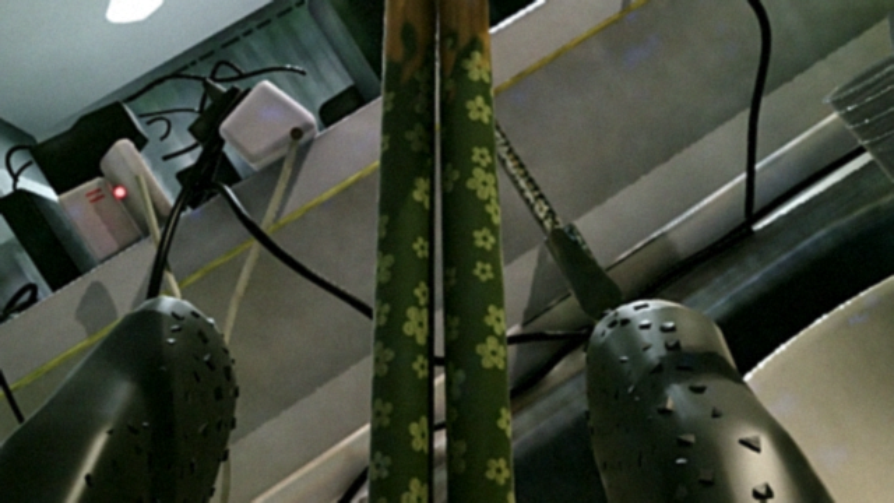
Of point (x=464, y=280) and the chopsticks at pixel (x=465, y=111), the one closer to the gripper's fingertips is point (x=464, y=280).
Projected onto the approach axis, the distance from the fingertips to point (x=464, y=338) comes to 6mm.
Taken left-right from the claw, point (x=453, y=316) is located 4mm right.
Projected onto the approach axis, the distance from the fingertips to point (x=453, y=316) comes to 9mm.
